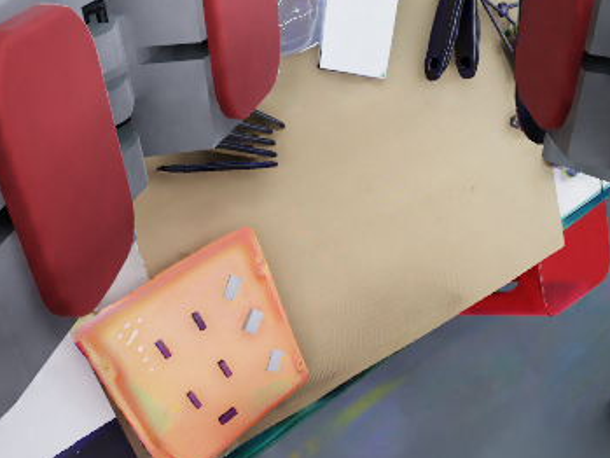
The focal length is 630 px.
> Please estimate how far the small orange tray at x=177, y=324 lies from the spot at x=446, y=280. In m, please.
0.32 meters
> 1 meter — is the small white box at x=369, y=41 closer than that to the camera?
yes
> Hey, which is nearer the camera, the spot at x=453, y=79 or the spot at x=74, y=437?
the spot at x=74, y=437
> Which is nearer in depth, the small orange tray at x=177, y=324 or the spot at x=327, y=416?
the small orange tray at x=177, y=324
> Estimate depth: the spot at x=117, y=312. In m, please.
0.46 meters
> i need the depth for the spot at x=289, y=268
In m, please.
0.56 meters
